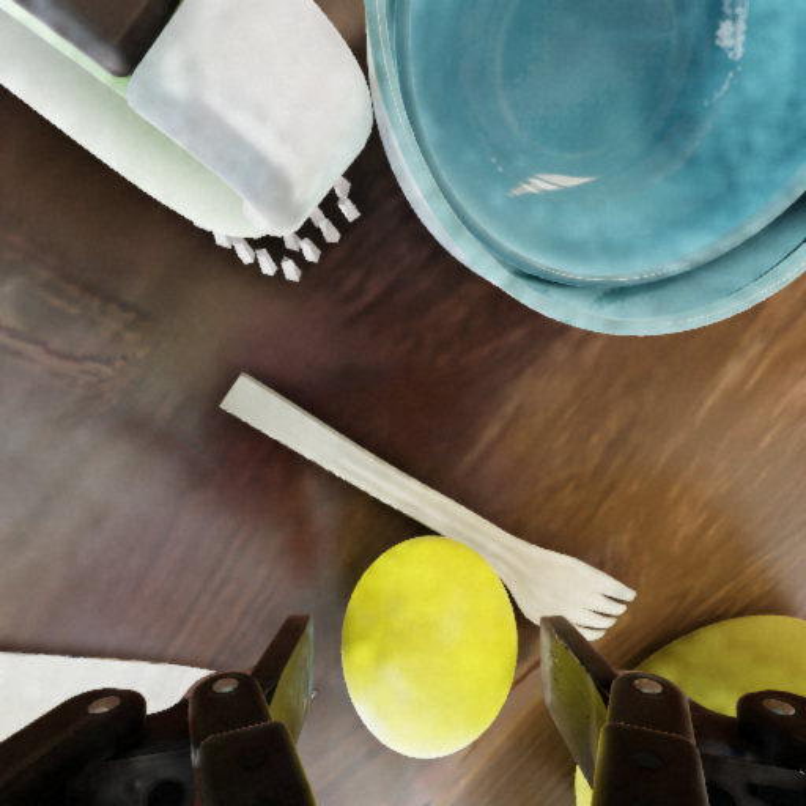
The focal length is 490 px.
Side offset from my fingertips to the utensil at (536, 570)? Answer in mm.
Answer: 34 millimetres right.
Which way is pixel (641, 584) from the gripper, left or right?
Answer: Right.
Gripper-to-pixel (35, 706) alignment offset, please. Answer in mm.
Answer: 111 millimetres left and 20 millimetres down.
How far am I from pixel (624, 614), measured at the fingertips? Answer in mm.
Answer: 86 millimetres.
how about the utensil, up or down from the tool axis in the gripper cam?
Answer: Up.
